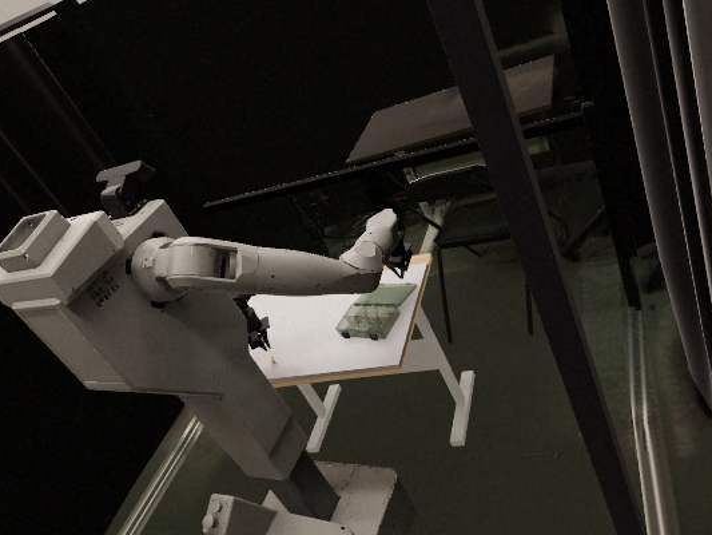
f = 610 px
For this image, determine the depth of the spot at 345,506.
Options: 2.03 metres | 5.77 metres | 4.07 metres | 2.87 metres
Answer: 2.03 metres
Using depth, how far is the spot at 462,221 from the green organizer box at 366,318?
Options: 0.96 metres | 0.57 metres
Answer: 0.96 metres
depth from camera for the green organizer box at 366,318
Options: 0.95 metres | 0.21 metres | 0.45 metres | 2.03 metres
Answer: 2.03 metres
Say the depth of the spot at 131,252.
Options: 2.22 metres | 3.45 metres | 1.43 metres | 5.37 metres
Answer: 1.43 metres
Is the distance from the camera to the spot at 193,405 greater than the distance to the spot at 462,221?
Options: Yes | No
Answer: No
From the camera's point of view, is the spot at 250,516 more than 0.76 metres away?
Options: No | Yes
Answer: Yes
